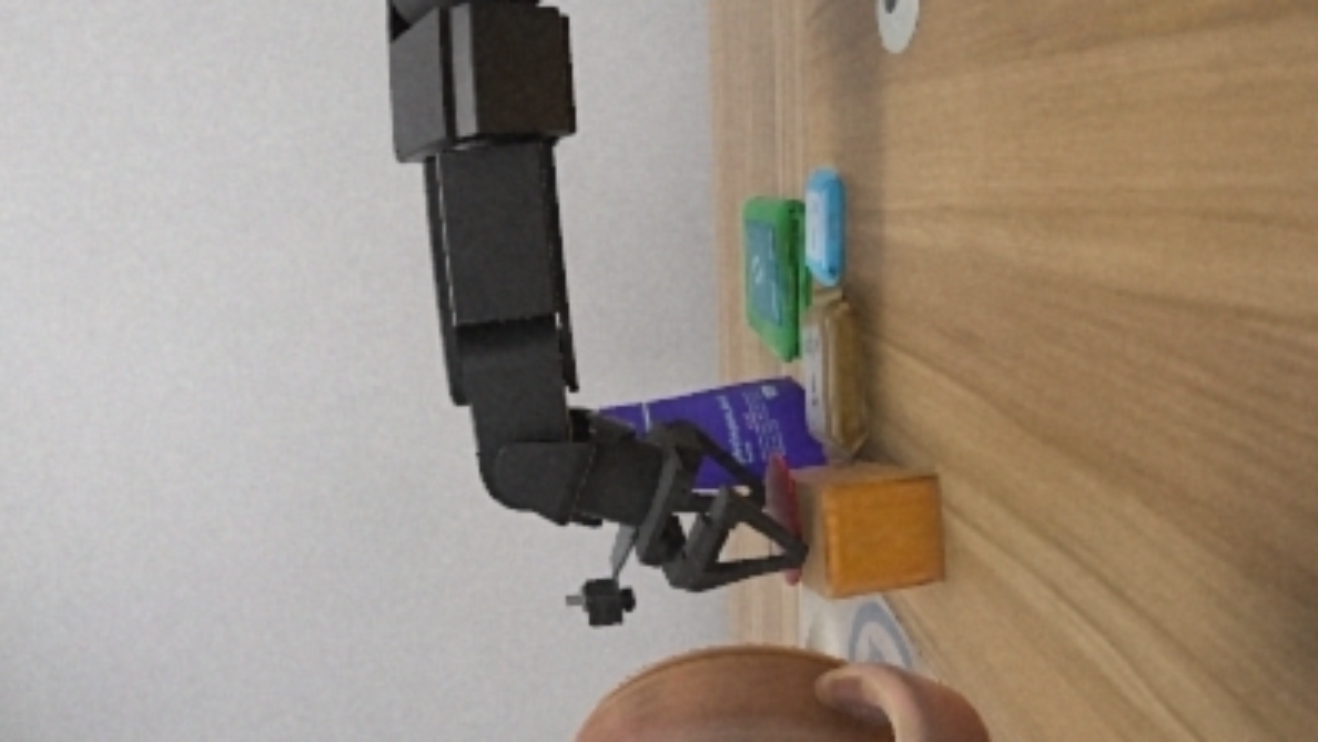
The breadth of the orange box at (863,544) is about 0.086 metres.
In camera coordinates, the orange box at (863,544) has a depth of 0.479 metres.
